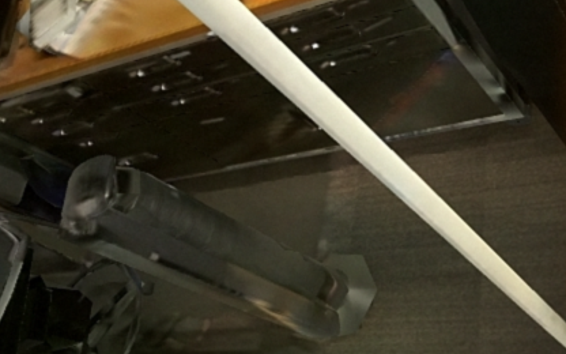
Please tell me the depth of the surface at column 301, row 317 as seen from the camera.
Roughly 7.3ft from the viewpoint.

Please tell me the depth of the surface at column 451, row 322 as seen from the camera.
Roughly 7.1ft from the viewpoint.

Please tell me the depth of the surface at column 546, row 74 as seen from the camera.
Roughly 5.7ft from the viewpoint.

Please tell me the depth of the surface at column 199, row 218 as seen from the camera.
Roughly 6.2ft from the viewpoint.

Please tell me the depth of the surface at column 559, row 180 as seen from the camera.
Roughly 7.0ft from the viewpoint.

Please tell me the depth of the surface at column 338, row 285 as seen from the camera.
Roughly 7.7ft from the viewpoint.

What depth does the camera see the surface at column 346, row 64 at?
The camera is 6.7ft from the surface at column 346, row 64.

